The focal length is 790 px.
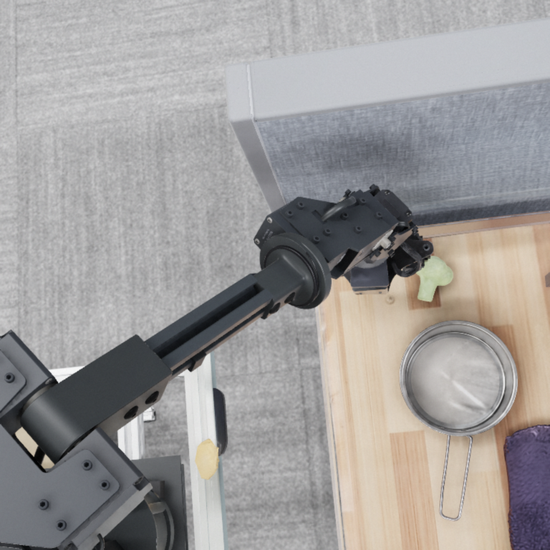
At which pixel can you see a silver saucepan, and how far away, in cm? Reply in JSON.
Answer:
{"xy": [455, 369], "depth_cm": 70.7}

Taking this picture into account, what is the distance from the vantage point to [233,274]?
138.5 centimetres

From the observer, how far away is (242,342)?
4.445 feet

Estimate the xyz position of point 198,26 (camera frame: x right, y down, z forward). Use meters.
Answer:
(-0.146, -0.476, 1.506)

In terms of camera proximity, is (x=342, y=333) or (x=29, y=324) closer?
(x=342, y=333)

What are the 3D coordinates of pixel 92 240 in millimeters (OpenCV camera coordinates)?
(-332, -63, 1436)

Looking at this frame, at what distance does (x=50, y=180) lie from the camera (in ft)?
4.839

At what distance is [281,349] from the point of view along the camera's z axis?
4.407 feet

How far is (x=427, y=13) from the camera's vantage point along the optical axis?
1.448m

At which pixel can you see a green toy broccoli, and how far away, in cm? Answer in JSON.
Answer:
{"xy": [430, 272], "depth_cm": 70.5}

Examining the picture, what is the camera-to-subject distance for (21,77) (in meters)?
1.534

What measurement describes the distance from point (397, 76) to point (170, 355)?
253 mm

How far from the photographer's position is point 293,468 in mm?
1296

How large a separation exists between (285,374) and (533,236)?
0.676m

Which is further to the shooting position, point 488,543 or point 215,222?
point 215,222

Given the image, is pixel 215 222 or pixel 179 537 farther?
pixel 215 222

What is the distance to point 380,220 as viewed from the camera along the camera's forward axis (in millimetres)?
517

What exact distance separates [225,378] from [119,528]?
2.388ft
